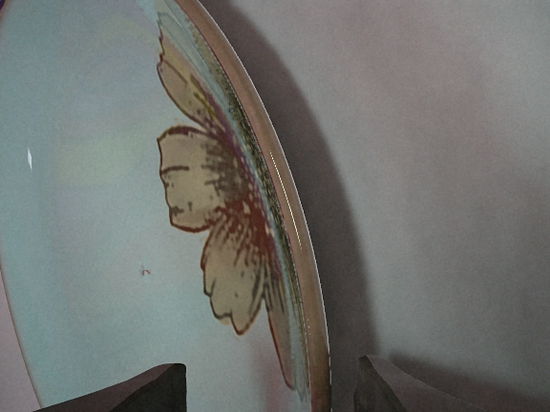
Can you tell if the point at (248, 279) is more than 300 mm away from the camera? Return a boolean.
false
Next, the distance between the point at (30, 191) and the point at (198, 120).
roughly 123 mm
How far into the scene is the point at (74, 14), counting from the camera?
The depth is 219 mm.
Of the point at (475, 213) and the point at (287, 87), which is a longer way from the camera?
The farther one is the point at (287, 87).
